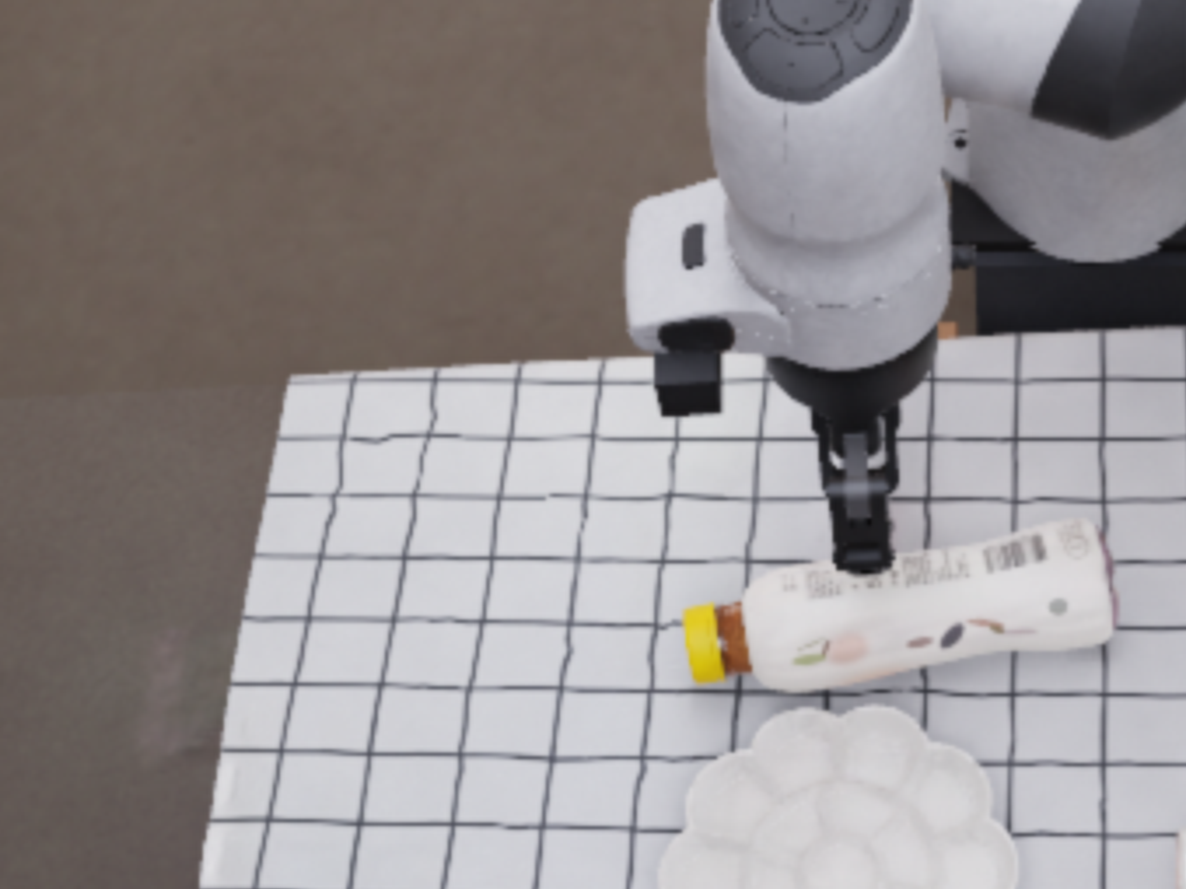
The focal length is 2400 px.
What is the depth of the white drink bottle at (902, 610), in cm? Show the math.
Physical size ~ 20.3 cm
Endpoints: (717, 640), (1111, 577)
Apparent size = sqrt((1111 - 717)**2 + (640 - 577)**2) = 399 px
Depth = focal length * physical size / apparent size = 2400 * 20.3 / 399 = 122.1 cm
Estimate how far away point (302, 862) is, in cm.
122.7
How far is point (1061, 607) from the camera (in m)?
1.211
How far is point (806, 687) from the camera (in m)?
1.227
